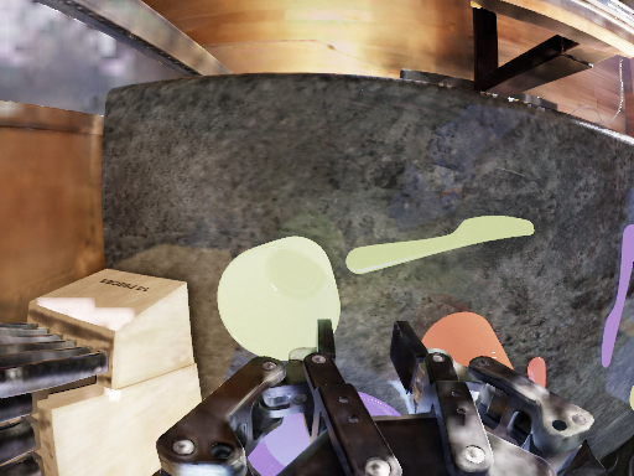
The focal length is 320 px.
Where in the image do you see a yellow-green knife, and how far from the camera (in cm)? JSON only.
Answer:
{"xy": [378, 260], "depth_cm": 25.8}

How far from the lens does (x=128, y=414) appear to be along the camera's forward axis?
175 millimetres

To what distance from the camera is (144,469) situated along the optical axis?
0.600 ft

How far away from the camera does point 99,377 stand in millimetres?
167

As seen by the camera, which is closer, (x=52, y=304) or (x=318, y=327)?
(x=318, y=327)

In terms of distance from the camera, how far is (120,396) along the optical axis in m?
0.170

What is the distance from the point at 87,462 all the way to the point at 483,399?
21.9 centimetres

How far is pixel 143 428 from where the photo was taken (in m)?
0.191

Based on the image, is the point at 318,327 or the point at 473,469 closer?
the point at 473,469

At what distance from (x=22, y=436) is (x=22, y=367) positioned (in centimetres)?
4.0

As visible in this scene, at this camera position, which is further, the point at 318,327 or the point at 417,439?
the point at 318,327

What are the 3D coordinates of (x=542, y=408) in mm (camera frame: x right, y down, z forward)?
(76, 57, 79)

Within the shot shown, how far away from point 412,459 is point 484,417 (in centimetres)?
6.1

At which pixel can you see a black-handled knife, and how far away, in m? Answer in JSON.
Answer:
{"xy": [32, 379], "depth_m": 0.103}

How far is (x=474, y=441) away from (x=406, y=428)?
0.022 metres

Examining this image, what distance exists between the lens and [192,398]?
285mm

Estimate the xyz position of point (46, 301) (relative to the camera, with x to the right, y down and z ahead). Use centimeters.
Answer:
(-21.6, 5.1, 19.0)

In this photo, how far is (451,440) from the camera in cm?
6.7

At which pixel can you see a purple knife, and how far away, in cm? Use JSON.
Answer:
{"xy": [628, 242], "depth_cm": 22.9}

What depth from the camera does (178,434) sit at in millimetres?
68
